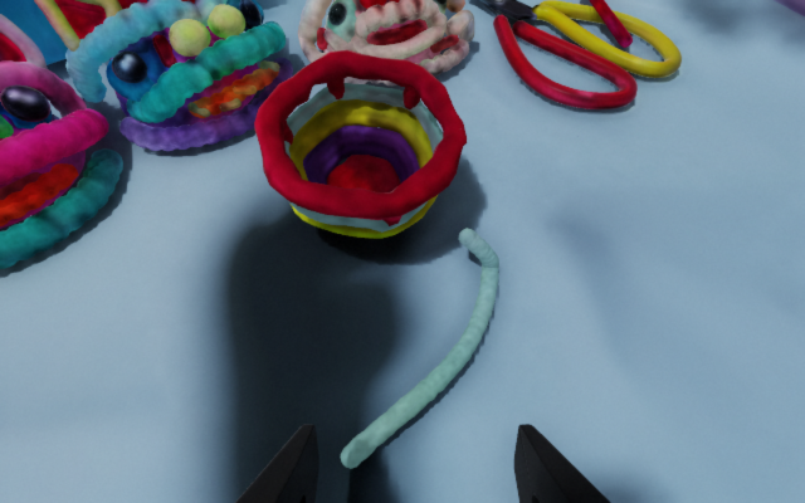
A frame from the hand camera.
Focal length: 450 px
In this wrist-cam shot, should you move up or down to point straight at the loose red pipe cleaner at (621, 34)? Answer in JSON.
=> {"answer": "up"}
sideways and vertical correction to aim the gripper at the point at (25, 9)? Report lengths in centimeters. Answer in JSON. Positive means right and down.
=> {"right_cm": -19, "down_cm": -10}
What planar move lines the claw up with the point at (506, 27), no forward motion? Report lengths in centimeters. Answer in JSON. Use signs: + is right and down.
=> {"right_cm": 6, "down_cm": -10}
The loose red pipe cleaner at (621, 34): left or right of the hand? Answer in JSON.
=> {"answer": "right"}
